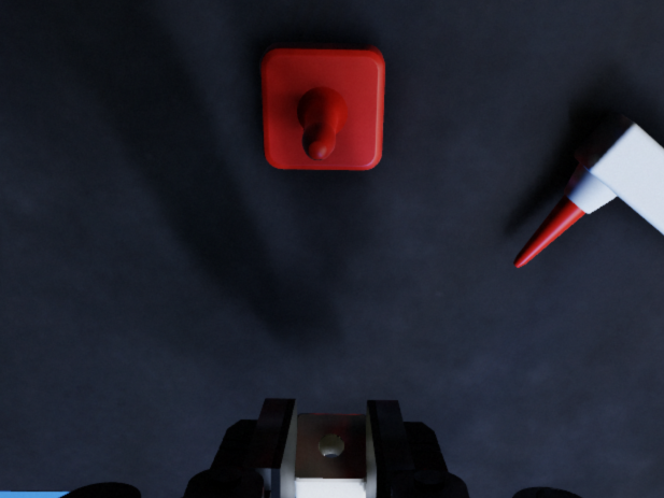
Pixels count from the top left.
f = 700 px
Q: Along the gripper's forward direction, how far do the fingertips have left to the red peg? Measure in cm.
A: 0.9 cm
Q: I need to line up with the white stick. How far sideways? Measure in cm.
A: 7.1 cm right
Q: How far must the end effector travel sideways and vertically to aim directly at the red peg? Measure in cm.
A: 0.5 cm left / 7.4 cm up
Q: Compute the up-down displacement of the white stick from the gripper's pointing axis in the gripper's frame. Measure in cm.
A: 5.4 cm up
